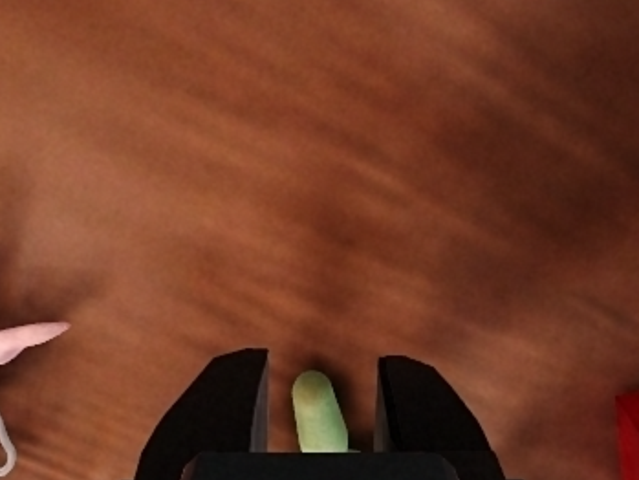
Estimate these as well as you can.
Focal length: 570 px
Distance from the claw tips to the green stuffed toy at x=314, y=420 is estimated at 1.8 cm.
